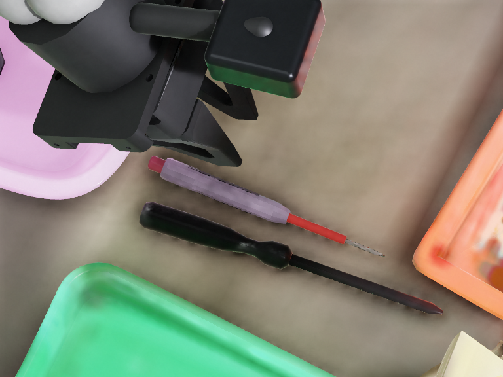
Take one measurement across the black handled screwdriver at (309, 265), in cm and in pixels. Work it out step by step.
Actual size ~ 15.9 cm
Edges: (141, 212), (436, 305)
Size in the image = sqrt((436 - 141)**2 + (305 - 212)**2) = 309 px
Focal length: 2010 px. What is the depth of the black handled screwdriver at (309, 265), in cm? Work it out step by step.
Distance = focal length * actual size / size in the image = 2010 * 15.9 / 309 = 103.4 cm
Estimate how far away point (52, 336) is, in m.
1.006
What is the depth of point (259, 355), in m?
1.006
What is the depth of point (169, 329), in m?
1.024
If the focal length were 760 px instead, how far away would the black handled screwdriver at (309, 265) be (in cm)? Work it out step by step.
Distance = focal length * actual size / size in the image = 760 * 15.9 / 309 = 39.1 cm
